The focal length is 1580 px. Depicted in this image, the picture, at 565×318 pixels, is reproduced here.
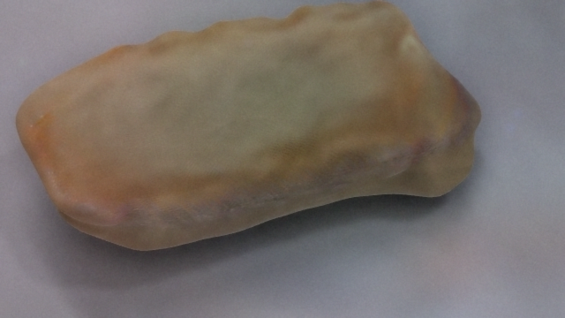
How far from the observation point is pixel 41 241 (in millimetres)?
534

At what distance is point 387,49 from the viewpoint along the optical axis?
0.519 m

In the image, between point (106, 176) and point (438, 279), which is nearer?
point (106, 176)

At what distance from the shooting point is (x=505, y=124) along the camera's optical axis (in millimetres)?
553

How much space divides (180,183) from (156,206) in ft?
0.035

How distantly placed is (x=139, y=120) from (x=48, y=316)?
0.073 m

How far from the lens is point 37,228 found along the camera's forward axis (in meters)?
0.535

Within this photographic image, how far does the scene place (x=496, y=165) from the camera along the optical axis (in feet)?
1.792

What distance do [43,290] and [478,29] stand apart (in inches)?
7.06

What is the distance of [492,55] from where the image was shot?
0.563 metres

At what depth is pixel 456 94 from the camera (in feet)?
1.727

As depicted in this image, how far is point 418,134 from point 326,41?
43 millimetres

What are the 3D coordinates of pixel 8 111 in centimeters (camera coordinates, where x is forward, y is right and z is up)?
(55.3, -9.6, 1.6)

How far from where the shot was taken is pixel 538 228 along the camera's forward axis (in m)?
0.537

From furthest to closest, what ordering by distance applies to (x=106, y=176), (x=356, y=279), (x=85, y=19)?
(x=85, y=19)
(x=356, y=279)
(x=106, y=176)

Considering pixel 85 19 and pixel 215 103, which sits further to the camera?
pixel 85 19

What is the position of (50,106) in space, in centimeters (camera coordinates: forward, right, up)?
(50.3, -7.4, 1.7)

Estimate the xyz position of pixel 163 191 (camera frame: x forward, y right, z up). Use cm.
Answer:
(49.8, -3.7, -1.0)

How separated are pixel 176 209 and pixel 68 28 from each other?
102mm

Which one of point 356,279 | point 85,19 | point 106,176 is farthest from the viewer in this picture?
point 85,19

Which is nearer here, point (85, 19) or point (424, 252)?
point (424, 252)

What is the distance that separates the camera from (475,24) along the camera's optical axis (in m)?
0.568

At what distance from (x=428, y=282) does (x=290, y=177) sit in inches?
2.51
